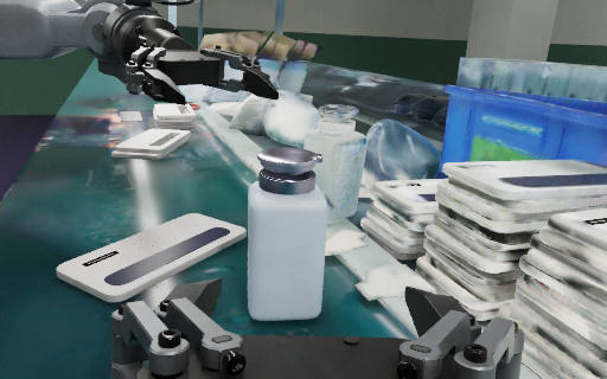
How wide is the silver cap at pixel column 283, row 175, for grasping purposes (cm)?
4cm

